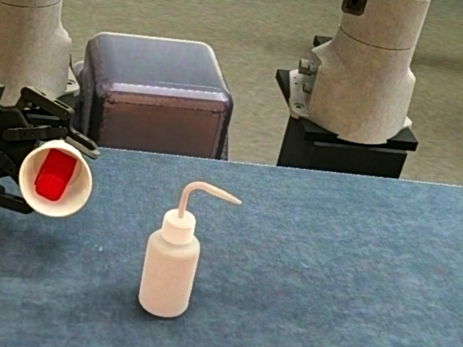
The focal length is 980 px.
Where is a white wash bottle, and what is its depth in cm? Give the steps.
Position in the image: (179, 269)
Edges: (143, 269), (193, 279)
Apparent size = √((193 − 143)² + (279 − 269)²) = 51 px
Actual size ≈ 5.2 cm
Depth = focal length × actual size / apparent size = 980 × 5.2 / 51 = 99.9 cm
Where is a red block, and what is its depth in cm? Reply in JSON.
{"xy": [48, 179], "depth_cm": 101.4}
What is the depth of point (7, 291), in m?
1.01
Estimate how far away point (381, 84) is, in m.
1.36
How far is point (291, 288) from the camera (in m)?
1.09
